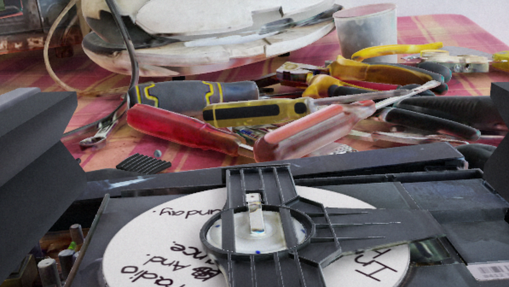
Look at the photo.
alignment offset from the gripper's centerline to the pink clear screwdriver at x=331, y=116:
38 mm right and 63 mm down
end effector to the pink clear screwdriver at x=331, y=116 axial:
270 mm
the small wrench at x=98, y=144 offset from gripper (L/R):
142 mm left
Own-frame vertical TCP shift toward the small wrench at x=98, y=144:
Down
